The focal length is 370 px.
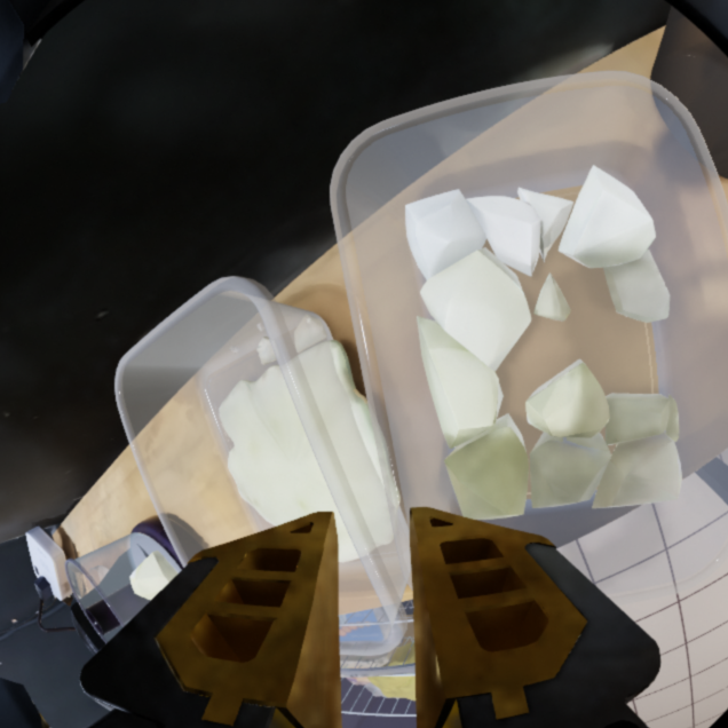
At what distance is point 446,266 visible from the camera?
139 millimetres

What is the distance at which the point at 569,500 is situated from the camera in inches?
4.73

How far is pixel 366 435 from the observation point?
16.4 cm

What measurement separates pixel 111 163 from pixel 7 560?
0.75 meters

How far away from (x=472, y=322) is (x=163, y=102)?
12.2cm

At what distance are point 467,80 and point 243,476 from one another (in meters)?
0.23

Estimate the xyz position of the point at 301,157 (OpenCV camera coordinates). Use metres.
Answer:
(-0.024, -0.079, 0.126)

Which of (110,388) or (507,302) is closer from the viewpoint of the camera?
(507,302)

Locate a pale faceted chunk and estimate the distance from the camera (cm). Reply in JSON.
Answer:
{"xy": [483, 294], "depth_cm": 12.7}

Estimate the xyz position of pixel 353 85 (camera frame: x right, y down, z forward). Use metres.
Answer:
(-0.004, -0.095, 0.102)

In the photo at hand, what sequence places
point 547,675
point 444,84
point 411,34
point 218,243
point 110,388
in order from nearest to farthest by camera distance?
1. point 547,675
2. point 411,34
3. point 444,84
4. point 218,243
5. point 110,388

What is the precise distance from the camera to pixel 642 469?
108 millimetres

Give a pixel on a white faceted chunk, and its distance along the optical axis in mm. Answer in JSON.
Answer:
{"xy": [617, 221], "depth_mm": 107}

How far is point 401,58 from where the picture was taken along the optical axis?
9.8cm

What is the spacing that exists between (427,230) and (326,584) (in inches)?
4.74

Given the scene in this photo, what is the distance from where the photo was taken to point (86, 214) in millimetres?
90

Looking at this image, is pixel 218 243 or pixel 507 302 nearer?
pixel 507 302

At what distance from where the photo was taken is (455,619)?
1.60 inches

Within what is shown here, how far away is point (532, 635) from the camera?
41mm
